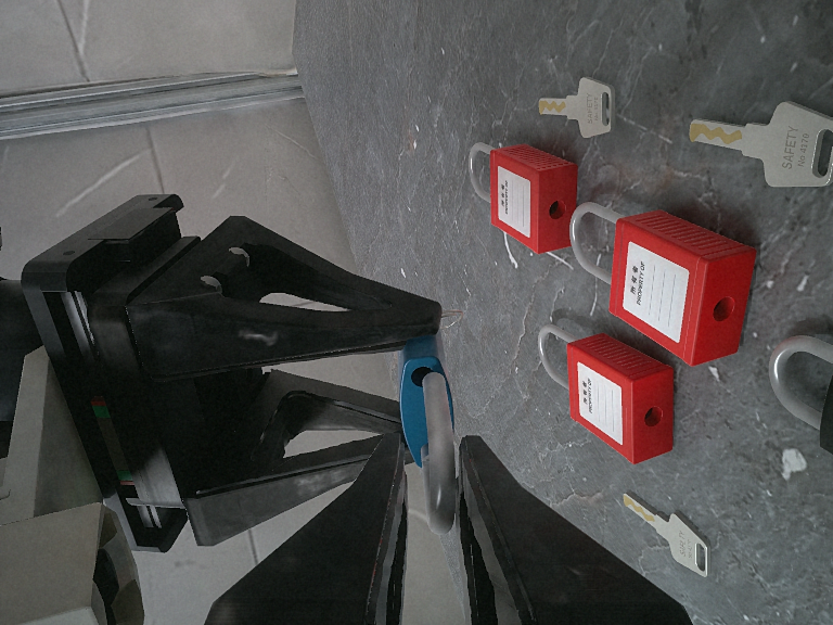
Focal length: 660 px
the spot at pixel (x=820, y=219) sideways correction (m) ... 0.109 to the right
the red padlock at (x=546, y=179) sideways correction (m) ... 0.052 to the right
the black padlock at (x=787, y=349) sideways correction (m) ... 0.106 to the right
